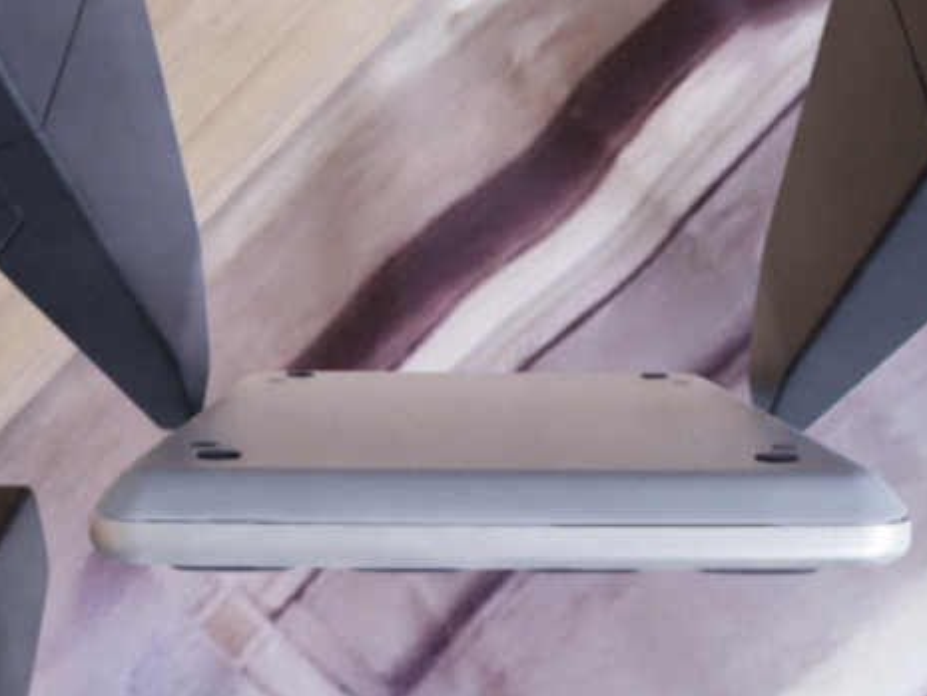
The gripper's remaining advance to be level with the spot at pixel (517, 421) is 0.010m.
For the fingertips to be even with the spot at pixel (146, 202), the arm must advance 0.027m.
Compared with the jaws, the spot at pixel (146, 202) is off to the left.
